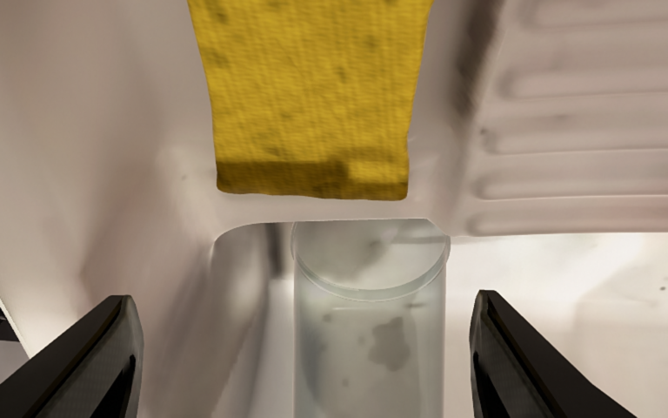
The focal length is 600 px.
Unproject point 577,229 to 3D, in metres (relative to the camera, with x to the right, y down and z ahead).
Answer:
(0.089, 0.008, 0.222)

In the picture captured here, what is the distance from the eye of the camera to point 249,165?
193 mm

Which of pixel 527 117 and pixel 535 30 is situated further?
pixel 527 117

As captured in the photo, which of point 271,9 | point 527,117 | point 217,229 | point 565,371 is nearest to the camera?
point 565,371

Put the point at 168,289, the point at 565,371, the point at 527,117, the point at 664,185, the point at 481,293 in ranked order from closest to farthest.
the point at 565,371 < the point at 481,293 < the point at 527,117 < the point at 664,185 < the point at 168,289

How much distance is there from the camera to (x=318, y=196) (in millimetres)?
202

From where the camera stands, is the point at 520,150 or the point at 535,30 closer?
the point at 535,30

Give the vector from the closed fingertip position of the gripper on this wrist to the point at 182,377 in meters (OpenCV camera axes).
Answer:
(-0.059, 0.047, 0.132)

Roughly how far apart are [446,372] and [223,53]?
363mm

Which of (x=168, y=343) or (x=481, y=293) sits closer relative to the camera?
(x=481, y=293)

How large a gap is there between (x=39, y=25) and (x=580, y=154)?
0.154m

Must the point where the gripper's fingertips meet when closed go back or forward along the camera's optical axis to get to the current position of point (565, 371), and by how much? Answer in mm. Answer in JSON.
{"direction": "back", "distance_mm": 33}

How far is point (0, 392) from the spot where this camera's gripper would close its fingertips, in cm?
5.6

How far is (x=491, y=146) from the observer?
0.599 ft

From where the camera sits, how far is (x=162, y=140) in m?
0.206

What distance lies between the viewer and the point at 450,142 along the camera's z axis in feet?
0.648

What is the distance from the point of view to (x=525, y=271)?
0.478 m

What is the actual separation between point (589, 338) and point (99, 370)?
1.508 ft

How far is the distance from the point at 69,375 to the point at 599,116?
15.2cm

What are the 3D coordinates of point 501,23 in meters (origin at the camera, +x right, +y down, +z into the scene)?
(0.041, -0.045, 0.149)

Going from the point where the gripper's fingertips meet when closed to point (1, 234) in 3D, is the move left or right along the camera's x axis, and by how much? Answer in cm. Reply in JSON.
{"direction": "left", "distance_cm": 7.4}

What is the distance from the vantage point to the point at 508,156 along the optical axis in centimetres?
18.9

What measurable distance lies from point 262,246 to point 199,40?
0.273 metres

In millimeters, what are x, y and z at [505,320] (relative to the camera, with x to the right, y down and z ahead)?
(30, 20, 105)

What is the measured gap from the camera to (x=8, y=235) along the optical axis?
0.144 m

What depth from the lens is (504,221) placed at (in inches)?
8.57

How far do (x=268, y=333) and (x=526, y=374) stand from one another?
366 millimetres
